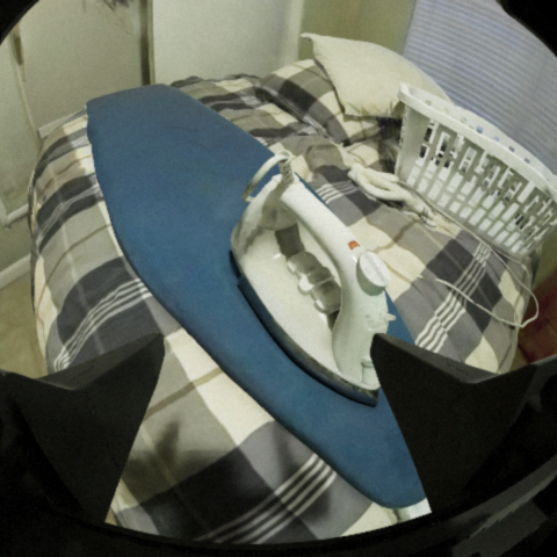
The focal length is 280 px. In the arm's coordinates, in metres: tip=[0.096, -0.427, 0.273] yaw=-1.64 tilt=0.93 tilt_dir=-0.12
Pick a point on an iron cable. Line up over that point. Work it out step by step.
Iron cable: at (288, 170)
Where the gripper would land: (241, 416)
Offset right in the image: about 0.027 m
Offset up in the image: about 0.174 m
Image right, in the arm's axes = (cos(yaw), sin(yaw)) = (cos(-1.64), sin(-1.64)) = (-0.069, -0.998)
Image up, in the arm's axes = (-sin(yaw), cos(yaw)) = (0.998, -0.069)
Move = offset right * image right + offset up * image up = 0.027 * (-0.069, -0.998) + 0.174 * (0.998, -0.069) = (0.172, -0.039) m
Goal = tip + move = (0.096, -0.427) + (0.172, -0.039) = (0.268, -0.466) m
Distance to move = sqrt(0.172^2 + (-0.039)^2) = 0.176 m
Lined up already (within 0.02 m)? 0.176 >= 0.02, so no
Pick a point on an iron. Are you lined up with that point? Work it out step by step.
Iron: at (277, 232)
Where the gripper would land: (241, 416)
Offset right in the image: about 0.030 m
Offset up in the image: about 0.178 m
Image right, in the arm's axes = (cos(yaw), sin(yaw)) = (cos(-1.64), sin(-1.64)) = (-0.069, -0.998)
Image up, in the arm's axes = (-sin(yaw), cos(yaw)) = (0.998, -0.069)
Move = offset right * image right + offset up * image up = 0.030 * (-0.069, -0.998) + 0.178 * (0.998, -0.069) = (0.176, -0.042) m
Goal = tip + move = (0.096, -0.427) + (0.176, -0.042) = (0.272, -0.469) m
Distance to move = sqrt(0.176^2 + (-0.042)^2) = 0.181 m
Lined up (within 0.02 m)? 0.181 >= 0.02, so no
